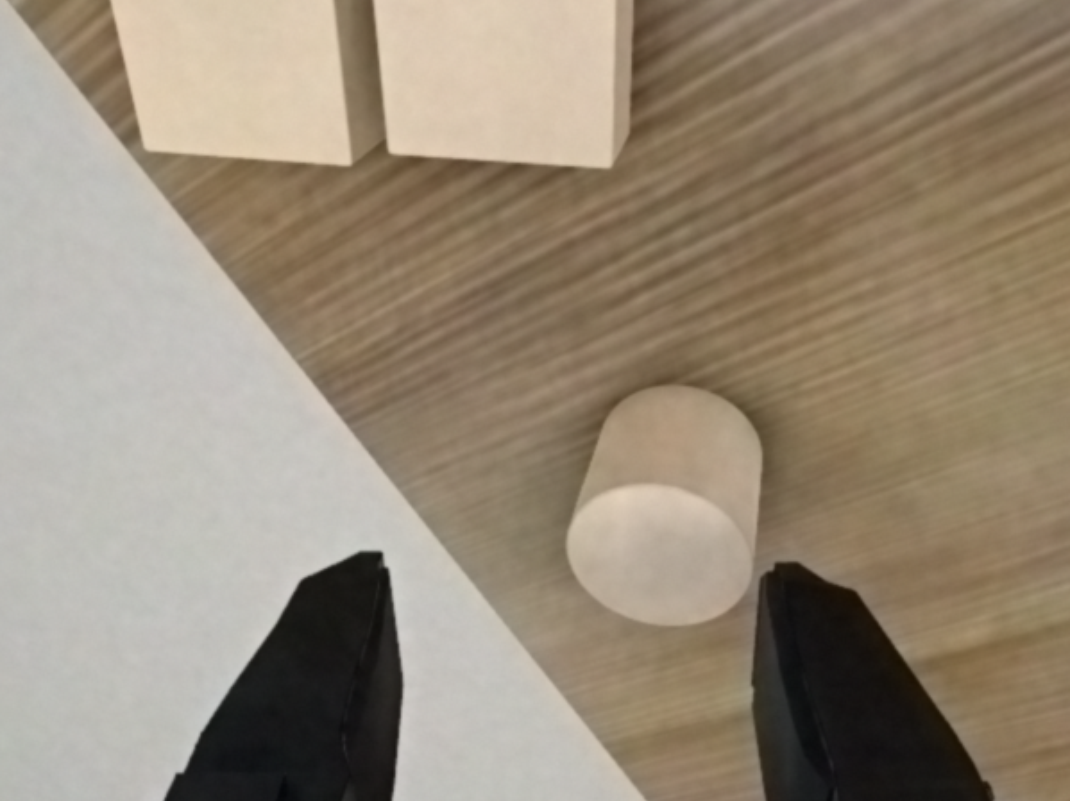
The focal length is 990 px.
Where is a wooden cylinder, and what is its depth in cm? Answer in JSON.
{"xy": [686, 560], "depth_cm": 15.2}
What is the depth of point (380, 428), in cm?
18.8
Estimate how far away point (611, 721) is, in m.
0.220
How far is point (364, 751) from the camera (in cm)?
10.6
